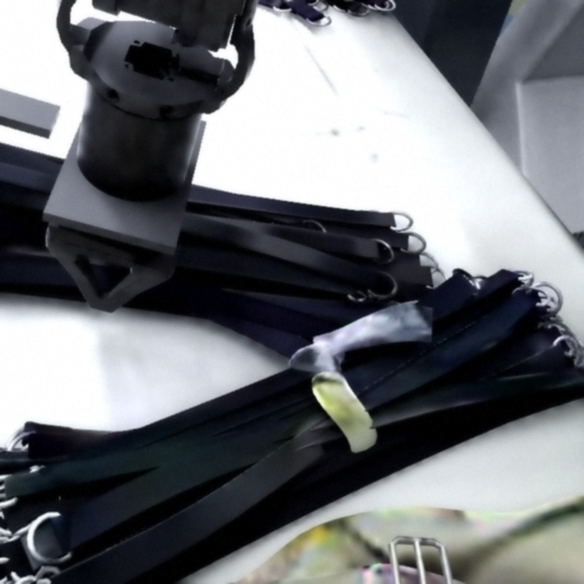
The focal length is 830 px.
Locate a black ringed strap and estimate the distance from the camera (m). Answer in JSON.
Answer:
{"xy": [286, 341], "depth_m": 0.502}

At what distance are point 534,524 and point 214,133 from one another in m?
0.366

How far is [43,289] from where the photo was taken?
0.500 metres

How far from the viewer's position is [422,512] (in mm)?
453

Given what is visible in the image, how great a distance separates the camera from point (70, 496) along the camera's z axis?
395 mm

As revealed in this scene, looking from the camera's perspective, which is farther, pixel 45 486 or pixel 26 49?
pixel 26 49

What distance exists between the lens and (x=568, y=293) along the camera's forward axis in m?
0.589

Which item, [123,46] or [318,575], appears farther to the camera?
[318,575]

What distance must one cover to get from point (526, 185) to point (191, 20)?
15.68 inches

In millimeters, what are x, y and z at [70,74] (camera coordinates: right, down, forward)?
(-177, -174, 661)

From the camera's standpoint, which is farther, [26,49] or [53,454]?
[26,49]

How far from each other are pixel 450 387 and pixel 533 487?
0.247 ft

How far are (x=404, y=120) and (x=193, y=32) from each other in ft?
1.228

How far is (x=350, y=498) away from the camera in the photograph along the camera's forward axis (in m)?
0.454

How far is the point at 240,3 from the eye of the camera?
327 millimetres

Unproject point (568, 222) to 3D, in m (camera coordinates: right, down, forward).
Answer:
(0.410, -0.104, 1.230)

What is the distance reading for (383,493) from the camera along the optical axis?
46.0 centimetres

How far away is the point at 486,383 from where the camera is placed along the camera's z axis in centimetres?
48.3
